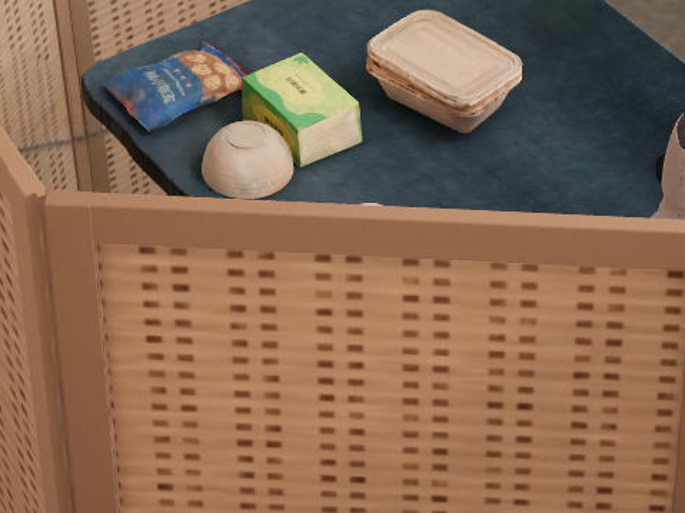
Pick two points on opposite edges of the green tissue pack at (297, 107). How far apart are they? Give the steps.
True size ~ 15.4 cm
Opposite edges: (256, 71), (344, 149)
Apparent size = sqrt((344 - 256)**2 + (149 - 71)**2) = 118 px
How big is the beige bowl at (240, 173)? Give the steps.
True size ~ 11.2 cm
Opposite edges: (203, 160), (291, 160)
Apparent size = 291 - 203 = 88 px
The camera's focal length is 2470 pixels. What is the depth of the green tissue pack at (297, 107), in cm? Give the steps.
Distance from the camera = focal length * true size / apparent size = 2470 * 15.4 / 118 = 322.4 cm
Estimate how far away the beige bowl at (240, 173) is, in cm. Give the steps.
Distance from the camera = focal length * true size / apparent size = 2470 * 11.2 / 88 = 314.4 cm
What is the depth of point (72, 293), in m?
1.71
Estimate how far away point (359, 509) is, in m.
1.84
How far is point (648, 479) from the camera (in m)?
1.81
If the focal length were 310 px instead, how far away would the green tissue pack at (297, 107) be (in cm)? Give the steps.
Distance from the camera = focal length * true size / apparent size = 310 * 15.4 / 118 = 40.5 cm
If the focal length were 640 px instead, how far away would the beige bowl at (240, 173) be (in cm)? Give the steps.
Distance from the camera = focal length * true size / apparent size = 640 * 11.2 / 88 = 81.5 cm
